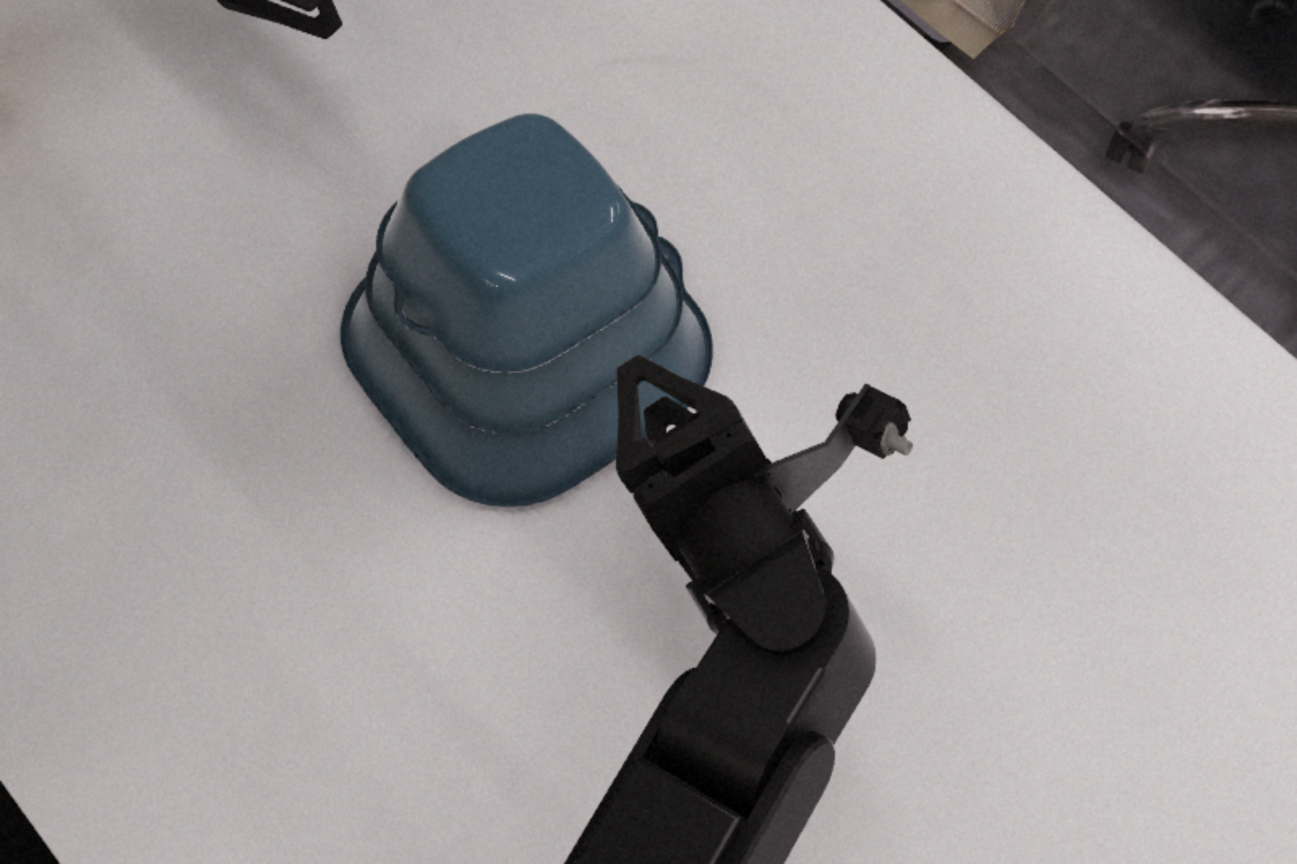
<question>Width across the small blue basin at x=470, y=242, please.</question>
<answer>154 millimetres</answer>
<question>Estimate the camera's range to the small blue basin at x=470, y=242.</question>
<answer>1070 millimetres</answer>
